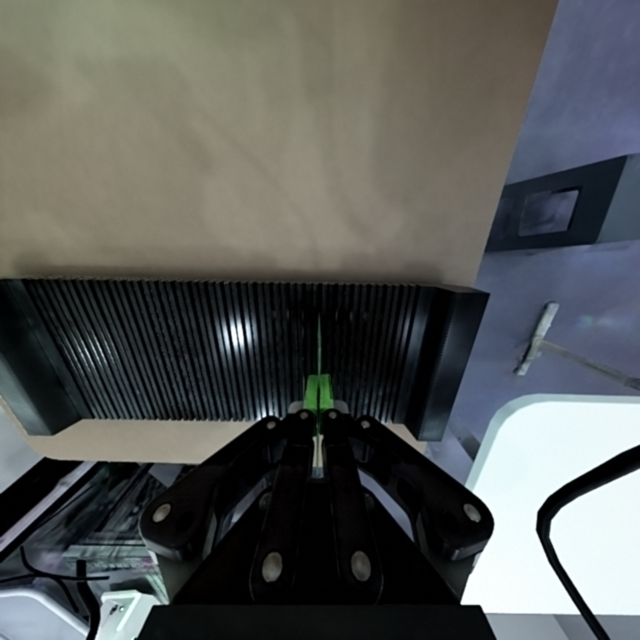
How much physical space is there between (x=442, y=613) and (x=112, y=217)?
0.31m

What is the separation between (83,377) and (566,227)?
1.90 meters

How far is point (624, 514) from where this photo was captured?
33.5cm

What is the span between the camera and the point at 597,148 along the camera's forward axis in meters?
0.92

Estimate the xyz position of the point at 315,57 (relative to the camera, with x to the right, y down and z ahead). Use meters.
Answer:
(-0.004, -0.204, 0.147)

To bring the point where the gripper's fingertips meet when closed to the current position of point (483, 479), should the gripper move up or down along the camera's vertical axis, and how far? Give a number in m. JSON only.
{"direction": "down", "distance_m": 0.201}

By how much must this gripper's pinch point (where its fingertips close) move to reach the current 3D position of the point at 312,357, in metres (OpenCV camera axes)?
(-0.008, -0.011, 0.061)

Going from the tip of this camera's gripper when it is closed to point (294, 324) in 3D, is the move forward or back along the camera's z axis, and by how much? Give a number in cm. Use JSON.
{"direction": "forward", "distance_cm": 4.2}

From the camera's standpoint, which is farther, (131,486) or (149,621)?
(131,486)

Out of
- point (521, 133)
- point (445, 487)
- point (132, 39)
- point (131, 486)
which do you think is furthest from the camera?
point (131, 486)

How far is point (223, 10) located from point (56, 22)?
0.413 ft

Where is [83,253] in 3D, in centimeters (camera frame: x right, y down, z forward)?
(-24.5, -6.9, 19.8)

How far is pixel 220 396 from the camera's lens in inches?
9.14

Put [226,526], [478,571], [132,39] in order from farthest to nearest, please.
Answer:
[226,526] → [478,571] → [132,39]

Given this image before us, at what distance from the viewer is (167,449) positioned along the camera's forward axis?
0.979 ft

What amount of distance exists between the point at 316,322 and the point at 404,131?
184mm

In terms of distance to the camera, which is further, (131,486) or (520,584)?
(131,486)

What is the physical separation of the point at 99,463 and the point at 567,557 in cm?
208.0

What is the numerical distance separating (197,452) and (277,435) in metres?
0.30

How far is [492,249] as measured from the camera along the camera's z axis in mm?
1013

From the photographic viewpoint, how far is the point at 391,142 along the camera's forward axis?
166mm

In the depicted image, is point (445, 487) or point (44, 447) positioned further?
point (44, 447)

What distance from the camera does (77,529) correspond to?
88.6 centimetres

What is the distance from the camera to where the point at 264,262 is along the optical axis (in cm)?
20.0

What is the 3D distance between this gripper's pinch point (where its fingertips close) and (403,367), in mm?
114

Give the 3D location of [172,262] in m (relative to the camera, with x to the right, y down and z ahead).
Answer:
(-0.155, -0.061, 0.201)

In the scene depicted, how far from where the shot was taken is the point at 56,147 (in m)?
0.17
